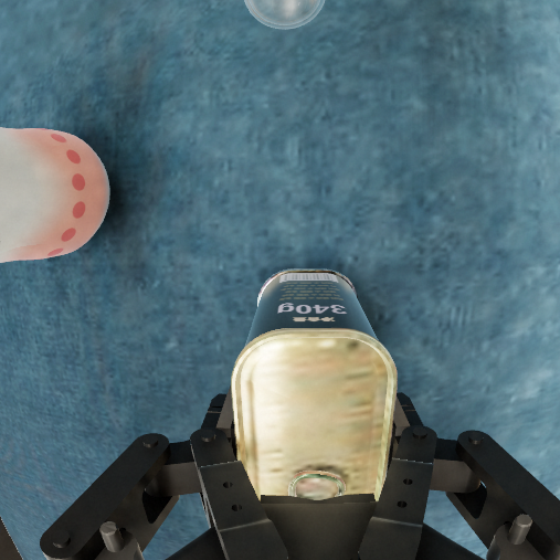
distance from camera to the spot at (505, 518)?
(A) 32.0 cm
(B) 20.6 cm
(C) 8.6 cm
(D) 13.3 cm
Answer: (C)
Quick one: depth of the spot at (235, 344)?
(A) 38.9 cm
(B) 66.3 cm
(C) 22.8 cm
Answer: (C)
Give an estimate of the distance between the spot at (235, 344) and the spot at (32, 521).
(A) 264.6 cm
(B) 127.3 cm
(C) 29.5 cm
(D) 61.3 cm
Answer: (C)
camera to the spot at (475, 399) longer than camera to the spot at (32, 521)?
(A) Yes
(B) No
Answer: (B)
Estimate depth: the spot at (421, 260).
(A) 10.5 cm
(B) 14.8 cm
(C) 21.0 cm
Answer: (C)
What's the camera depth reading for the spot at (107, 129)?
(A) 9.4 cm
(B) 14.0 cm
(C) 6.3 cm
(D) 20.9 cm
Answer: (D)
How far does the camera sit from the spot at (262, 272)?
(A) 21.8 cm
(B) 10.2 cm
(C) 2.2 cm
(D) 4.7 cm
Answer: (A)
